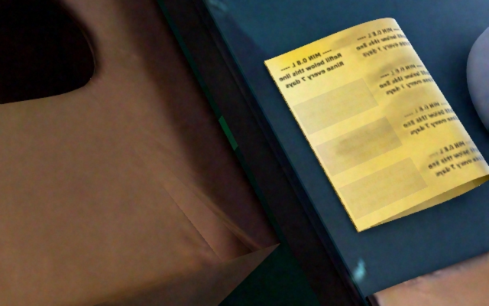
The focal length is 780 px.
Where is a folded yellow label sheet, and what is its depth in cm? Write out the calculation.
Location: (437, 157)
Endpoints: (331, 34), (427, 208)
Apparent size = sqrt((427 - 331)^2 + (208 - 34)^2) = 199 px
Real size: about 15.3 cm
Depth = focal length * real size / apparent size = 780 * 15.3 / 199 = 60.0 cm
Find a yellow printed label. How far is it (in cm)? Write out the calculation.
Location: (342, 157)
Endpoints: (323, 161), (394, 130)
Apparent size = sqrt((394 - 323)^2 + (161 - 130)^2) = 77 px
Real size: about 6.0 cm
Depth = focal length * real size / apparent size = 780 * 6.0 / 77 = 60.8 cm
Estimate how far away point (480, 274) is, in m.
0.570
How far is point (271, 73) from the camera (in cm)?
59.3
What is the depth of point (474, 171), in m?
0.575
